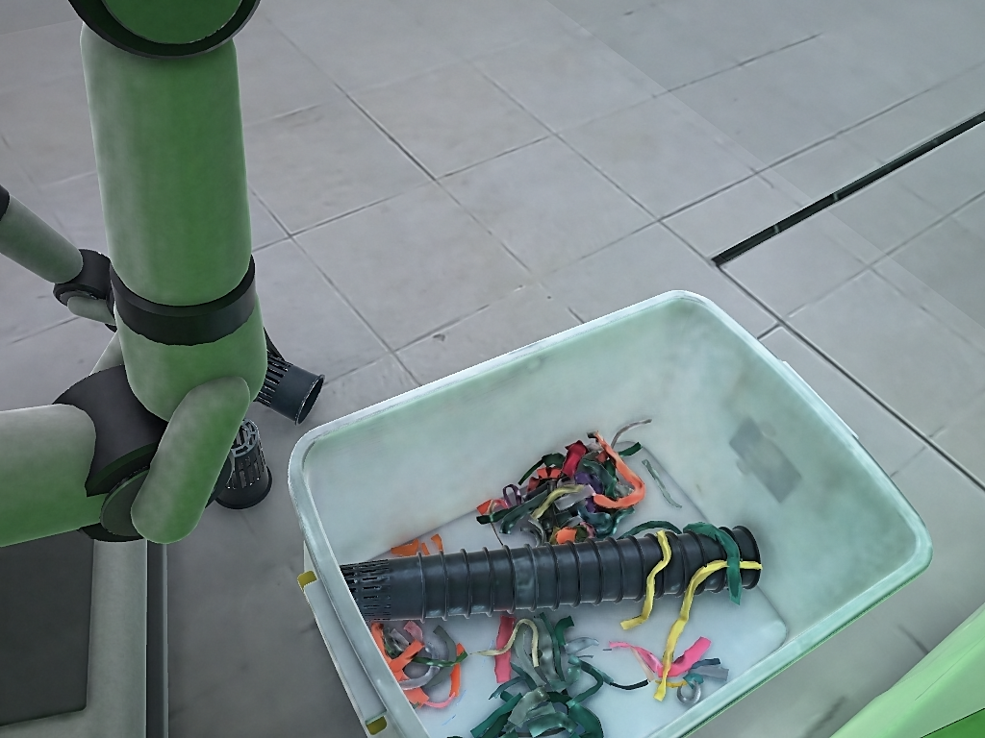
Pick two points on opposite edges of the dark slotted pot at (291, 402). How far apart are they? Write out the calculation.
Physical size ≈ 6.7 cm
Opposite edges: (278, 413), (296, 366)
Size in pixels = √((296 - 278)² + (413 - 366)²) = 50 px
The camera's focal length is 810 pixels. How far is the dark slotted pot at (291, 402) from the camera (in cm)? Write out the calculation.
Distance = focal length × physical size / size in pixels = 810 × 6.7 / 50 = 108.5 cm
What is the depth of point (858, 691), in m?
1.013
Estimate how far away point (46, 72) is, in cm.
156.3
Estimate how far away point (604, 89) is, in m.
1.799
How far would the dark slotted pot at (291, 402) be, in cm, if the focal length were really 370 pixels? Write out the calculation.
Distance = focal length × physical size / size in pixels = 370 × 6.7 / 50 = 49.6 cm
